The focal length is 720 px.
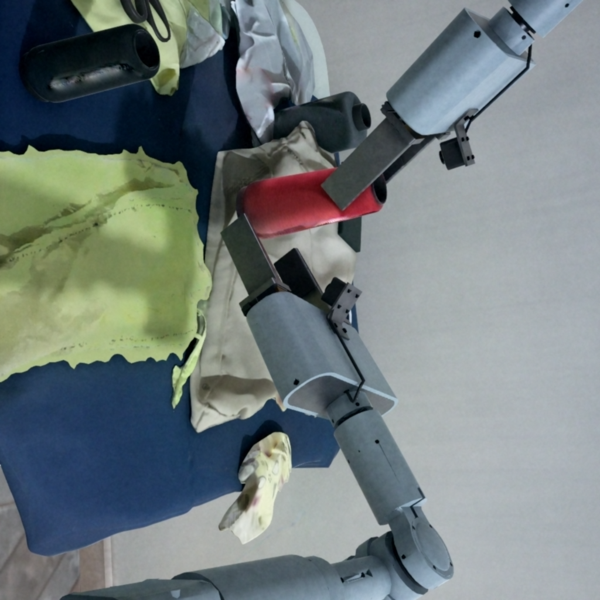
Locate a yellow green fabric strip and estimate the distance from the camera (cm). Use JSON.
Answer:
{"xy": [177, 378], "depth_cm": 78.7}

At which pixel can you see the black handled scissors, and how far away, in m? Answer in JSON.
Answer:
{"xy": [141, 6], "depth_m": 0.766}

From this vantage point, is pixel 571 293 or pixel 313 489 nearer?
pixel 571 293

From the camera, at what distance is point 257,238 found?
63.2 cm

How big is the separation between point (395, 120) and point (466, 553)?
85.7 centimetres

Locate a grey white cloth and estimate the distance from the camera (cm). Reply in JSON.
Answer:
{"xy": [272, 62], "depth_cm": 95.8}

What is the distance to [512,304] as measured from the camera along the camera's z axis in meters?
1.172

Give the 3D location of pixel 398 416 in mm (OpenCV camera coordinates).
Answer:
(172, 204, 1257)

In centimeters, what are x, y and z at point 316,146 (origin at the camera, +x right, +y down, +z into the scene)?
(2.2, -19.7, 92.6)

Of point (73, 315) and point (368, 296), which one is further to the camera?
point (368, 296)

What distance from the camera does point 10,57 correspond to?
2.106 ft

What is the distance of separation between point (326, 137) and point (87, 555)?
112.5 cm

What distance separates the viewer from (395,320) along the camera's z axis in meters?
1.270

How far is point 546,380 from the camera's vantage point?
3.736ft

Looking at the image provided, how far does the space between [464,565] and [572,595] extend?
6.65 inches

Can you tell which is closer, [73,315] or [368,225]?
[73,315]

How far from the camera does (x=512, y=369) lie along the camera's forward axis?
116.6cm

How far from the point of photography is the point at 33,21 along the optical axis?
670 mm

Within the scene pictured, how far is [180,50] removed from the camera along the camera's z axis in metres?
0.831

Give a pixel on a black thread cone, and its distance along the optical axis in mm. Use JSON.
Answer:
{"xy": [118, 64], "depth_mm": 609}

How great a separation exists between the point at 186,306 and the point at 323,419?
36.5 centimetres

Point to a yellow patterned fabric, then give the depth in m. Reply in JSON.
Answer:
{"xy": [262, 467], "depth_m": 0.858}
